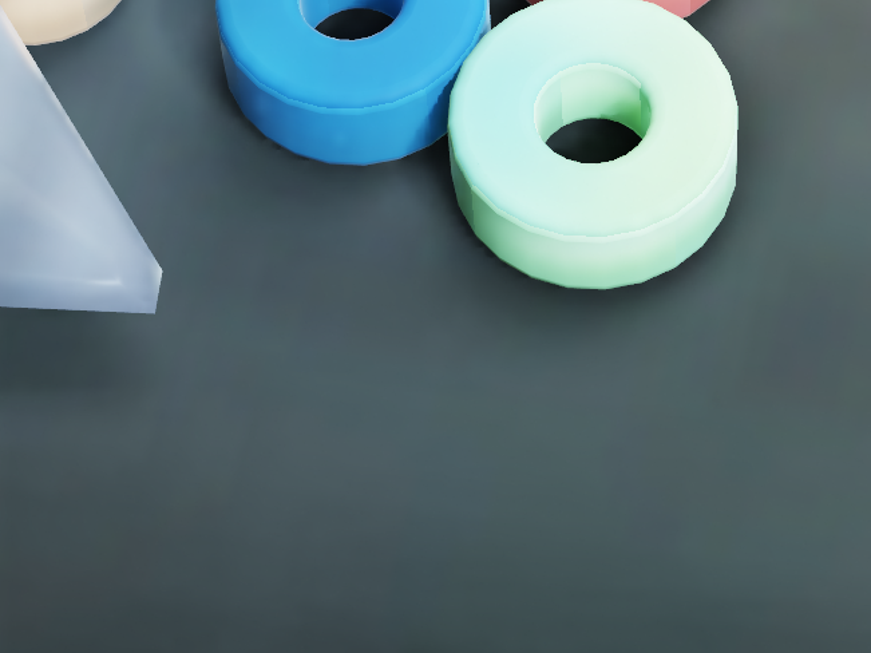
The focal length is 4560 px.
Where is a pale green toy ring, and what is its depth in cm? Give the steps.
Position in the image: (497, 127)
Edges: (448, 141), (737, 141)
Size in pixels = 737 - 448 = 289 px
Physical size ≈ 3.7 cm
Distance = focal length · physical size / size in pixels = 4560 · 3.7 / 289 = 58.4 cm
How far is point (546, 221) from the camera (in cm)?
58.3
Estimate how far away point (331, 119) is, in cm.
59.3
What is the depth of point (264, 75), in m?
0.59
